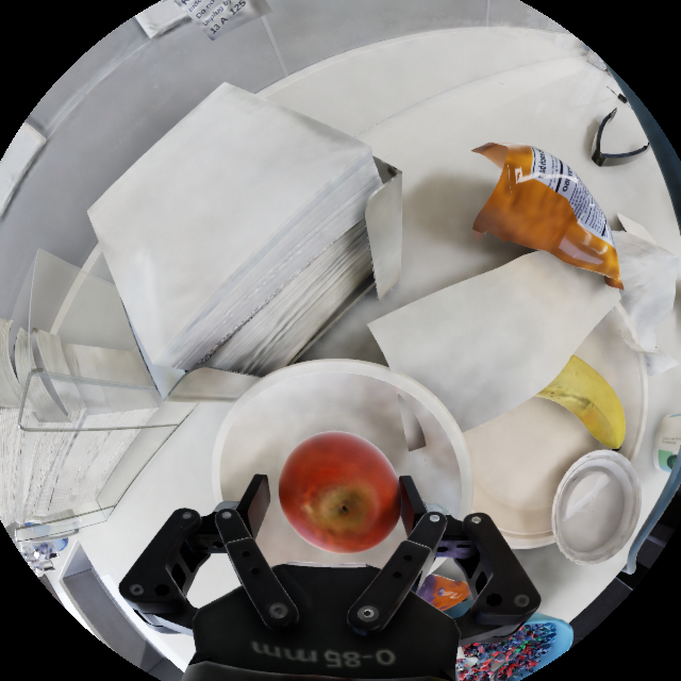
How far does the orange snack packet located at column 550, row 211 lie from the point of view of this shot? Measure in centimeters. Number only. 12
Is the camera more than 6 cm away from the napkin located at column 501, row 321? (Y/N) Y.
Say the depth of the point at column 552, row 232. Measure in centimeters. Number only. 14
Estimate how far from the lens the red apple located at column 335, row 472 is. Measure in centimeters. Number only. 12
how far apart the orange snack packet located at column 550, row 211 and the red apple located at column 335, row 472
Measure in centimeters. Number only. 21
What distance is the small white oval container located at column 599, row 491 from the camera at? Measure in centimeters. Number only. 11
